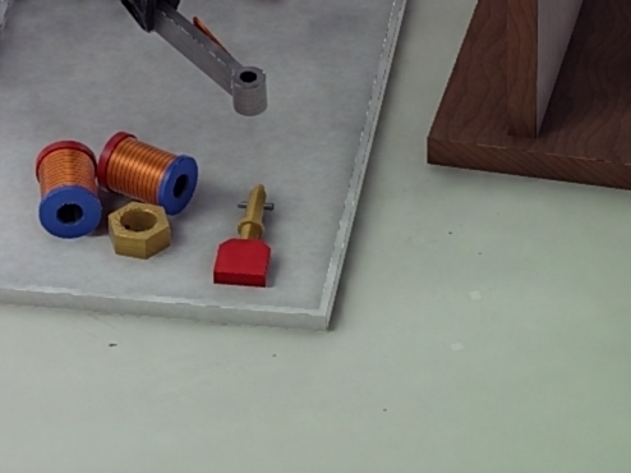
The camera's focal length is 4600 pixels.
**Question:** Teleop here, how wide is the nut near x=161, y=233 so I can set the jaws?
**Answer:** 0.03 m

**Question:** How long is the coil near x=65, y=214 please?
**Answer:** 0.05 m

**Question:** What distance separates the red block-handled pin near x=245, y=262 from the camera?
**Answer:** 2.09 m

